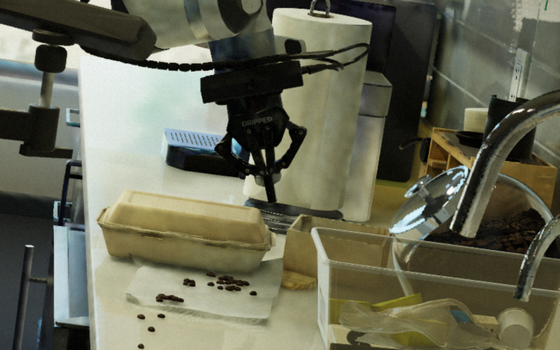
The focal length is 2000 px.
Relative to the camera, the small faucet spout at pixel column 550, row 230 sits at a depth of 6.8 ft.
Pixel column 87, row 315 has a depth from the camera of 8.2 ft.
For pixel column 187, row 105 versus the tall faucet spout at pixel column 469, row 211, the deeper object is pixel column 187, row 105.
